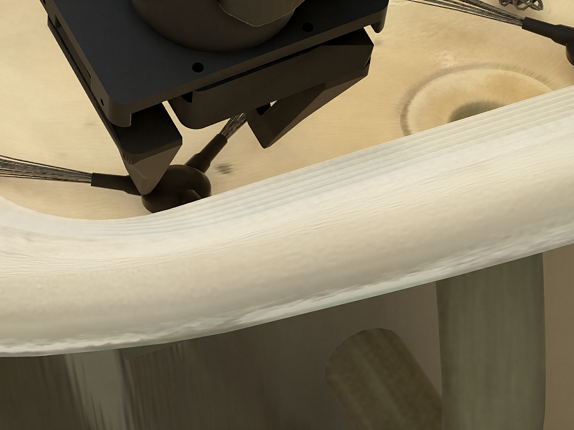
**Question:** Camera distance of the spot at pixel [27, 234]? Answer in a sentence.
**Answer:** Seen from the camera, the spot at pixel [27, 234] lies at a depth of 527 mm.

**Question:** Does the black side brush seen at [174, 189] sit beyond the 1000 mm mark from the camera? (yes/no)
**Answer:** No.

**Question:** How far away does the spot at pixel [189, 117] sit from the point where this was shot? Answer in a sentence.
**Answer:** The camera sees the spot at pixel [189, 117] at a depth of 773 mm.

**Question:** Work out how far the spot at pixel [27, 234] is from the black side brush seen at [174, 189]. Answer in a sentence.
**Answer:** The real-world distance between the spot at pixel [27, 234] and the black side brush seen at [174, 189] is approximately 325 mm.

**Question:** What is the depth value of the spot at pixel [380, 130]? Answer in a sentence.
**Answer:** The spot at pixel [380, 130] has a depth from the camera of 909 mm.

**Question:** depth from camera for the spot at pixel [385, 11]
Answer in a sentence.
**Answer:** In this image, the depth of the spot at pixel [385, 11] is roughly 781 mm.

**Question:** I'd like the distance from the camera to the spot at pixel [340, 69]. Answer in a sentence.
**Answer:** The camera is separated from the spot at pixel [340, 69] by 793 mm.

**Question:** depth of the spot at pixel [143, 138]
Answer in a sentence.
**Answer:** The camera depth at the spot at pixel [143, 138] is 776 mm.

